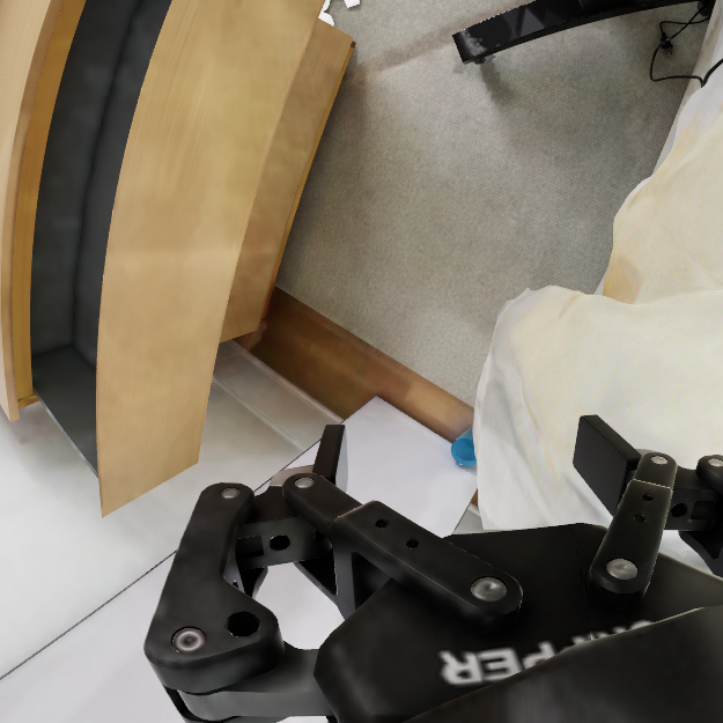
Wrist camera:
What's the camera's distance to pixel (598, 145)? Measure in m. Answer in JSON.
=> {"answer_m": 0.736}
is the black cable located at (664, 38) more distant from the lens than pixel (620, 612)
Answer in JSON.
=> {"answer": true}
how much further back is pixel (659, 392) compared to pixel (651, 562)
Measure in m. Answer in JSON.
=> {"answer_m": 0.142}
